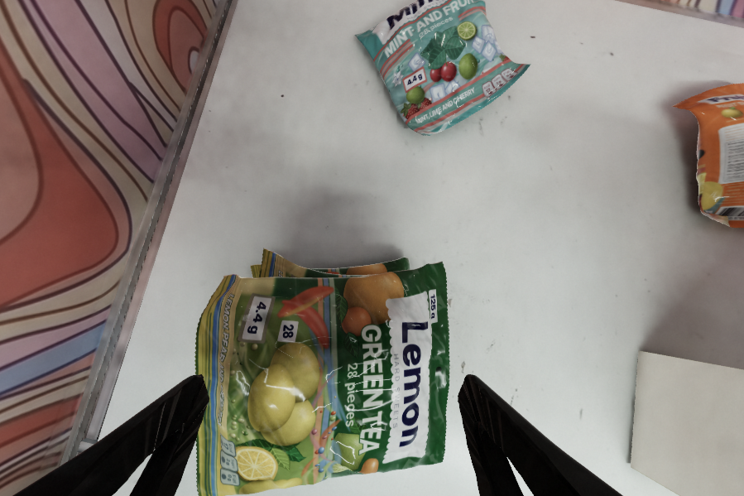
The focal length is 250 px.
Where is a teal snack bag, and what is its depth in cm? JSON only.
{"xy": [435, 42], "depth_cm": 24.7}
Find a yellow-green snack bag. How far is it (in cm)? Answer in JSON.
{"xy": [359, 348], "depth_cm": 13.7}
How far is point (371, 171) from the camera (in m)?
0.272
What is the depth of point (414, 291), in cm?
14.6
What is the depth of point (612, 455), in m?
0.240
